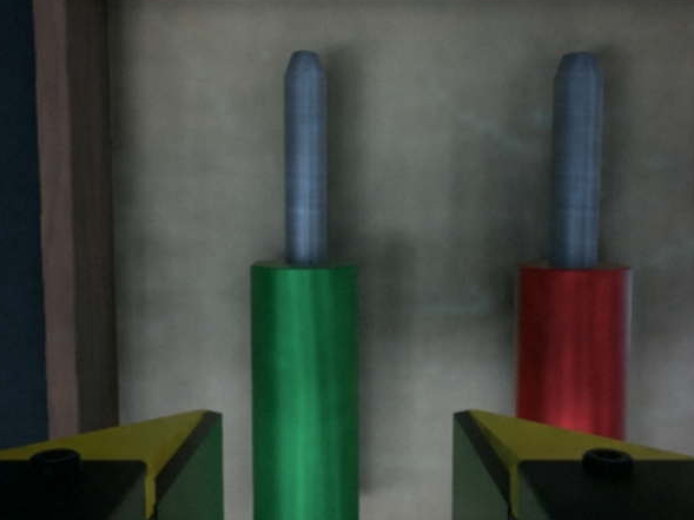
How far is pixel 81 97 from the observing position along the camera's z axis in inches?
5.03

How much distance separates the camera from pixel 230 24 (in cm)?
14.3

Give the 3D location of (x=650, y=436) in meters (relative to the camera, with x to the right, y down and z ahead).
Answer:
(0.056, 0.033, 0.149)

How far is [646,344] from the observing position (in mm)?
147

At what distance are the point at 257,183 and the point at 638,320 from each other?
0.073 meters

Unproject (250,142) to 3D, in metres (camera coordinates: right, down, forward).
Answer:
(-0.017, -0.021, 0.144)

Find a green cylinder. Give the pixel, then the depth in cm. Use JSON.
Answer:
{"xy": [322, 499], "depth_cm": 13.1}

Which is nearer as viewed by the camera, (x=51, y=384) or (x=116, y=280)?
(x=51, y=384)

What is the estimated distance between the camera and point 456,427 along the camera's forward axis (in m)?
0.096

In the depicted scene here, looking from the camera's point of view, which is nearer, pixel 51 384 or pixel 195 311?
pixel 51 384

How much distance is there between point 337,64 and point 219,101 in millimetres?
22

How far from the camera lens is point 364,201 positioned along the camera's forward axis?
14.5 cm

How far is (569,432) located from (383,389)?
0.227ft

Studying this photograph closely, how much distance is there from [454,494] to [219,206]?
0.070 m

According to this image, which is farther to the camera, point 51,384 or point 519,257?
point 519,257

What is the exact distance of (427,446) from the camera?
149 mm

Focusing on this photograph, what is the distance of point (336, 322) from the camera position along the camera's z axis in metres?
0.130

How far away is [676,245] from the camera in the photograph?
14.6cm
